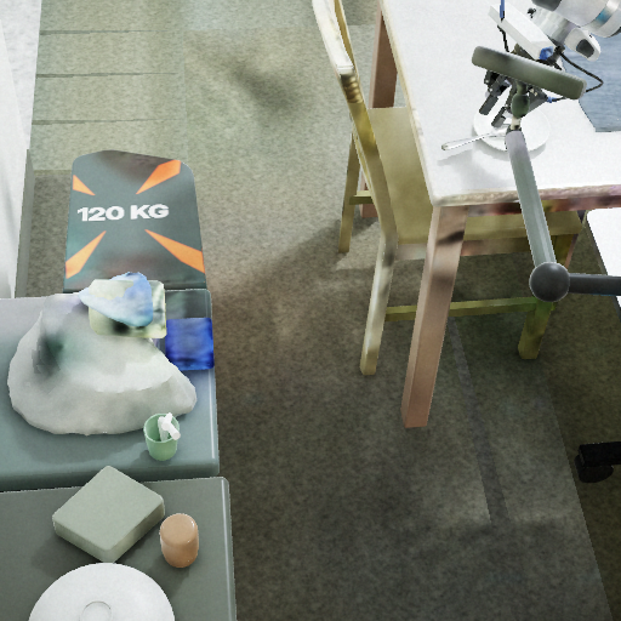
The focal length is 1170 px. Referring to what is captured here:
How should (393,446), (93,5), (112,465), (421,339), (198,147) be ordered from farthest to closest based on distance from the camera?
(93,5)
(198,147)
(393,446)
(421,339)
(112,465)

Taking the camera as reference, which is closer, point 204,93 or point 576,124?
point 576,124

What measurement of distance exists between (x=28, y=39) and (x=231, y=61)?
602 mm

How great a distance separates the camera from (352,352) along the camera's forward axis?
2.73m

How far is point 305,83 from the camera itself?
10.980ft

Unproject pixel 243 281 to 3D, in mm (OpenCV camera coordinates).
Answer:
(-165, -70, 2855)

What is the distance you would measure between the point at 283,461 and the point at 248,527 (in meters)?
0.18

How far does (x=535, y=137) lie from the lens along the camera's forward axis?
6.862 feet

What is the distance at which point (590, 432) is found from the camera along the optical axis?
2605mm

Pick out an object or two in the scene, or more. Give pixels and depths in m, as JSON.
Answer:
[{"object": "silver spoon", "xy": [451, 144], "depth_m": 2.049}, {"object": "small jar", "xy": [181, 554], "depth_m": 1.829}, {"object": "chair", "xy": [392, 131], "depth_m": 2.553}, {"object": "box", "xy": [97, 533], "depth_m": 1.849}]

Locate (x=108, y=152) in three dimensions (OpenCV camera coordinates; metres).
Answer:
(-0.430, -0.337, 2.484)

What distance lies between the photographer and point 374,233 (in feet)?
9.76

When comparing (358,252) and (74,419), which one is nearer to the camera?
(74,419)

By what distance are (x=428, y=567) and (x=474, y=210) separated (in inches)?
29.99

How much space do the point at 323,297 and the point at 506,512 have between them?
2.296 feet

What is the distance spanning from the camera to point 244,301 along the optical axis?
9.237ft

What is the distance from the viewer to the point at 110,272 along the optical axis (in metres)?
2.27

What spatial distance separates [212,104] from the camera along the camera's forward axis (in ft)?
10.74
